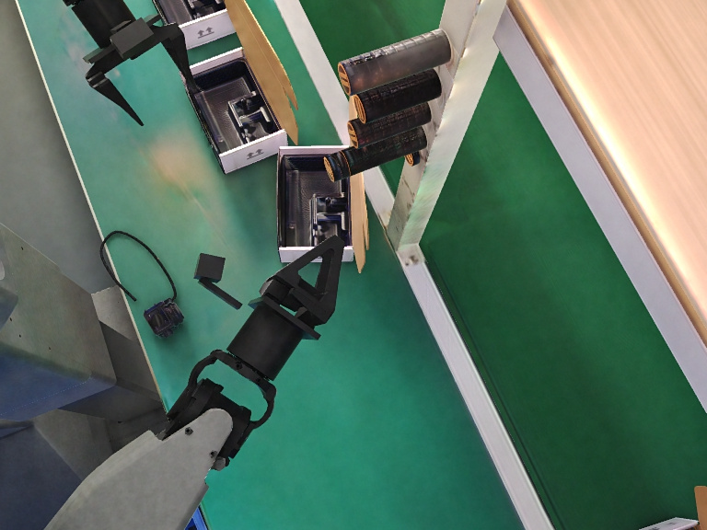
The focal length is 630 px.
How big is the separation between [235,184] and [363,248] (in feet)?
0.973

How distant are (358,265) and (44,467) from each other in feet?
2.518

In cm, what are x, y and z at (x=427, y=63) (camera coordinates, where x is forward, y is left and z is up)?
(52.9, -6.2, 17.0)

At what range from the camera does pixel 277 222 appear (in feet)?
3.112

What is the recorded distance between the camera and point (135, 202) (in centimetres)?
100.9

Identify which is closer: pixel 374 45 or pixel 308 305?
pixel 308 305

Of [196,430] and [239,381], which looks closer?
[196,430]

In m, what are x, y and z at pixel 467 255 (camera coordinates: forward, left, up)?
(1.014, -0.184, 0.016)

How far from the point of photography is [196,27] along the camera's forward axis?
41.69 inches

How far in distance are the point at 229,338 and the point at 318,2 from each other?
63.8 centimetres

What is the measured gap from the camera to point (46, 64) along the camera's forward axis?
107.9 cm

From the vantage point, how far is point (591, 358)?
970 millimetres

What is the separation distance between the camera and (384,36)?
1135mm

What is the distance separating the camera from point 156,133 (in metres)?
1.048

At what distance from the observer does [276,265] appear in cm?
98.7

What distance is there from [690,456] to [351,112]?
71.8 cm

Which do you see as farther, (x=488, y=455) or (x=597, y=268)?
(x=597, y=268)
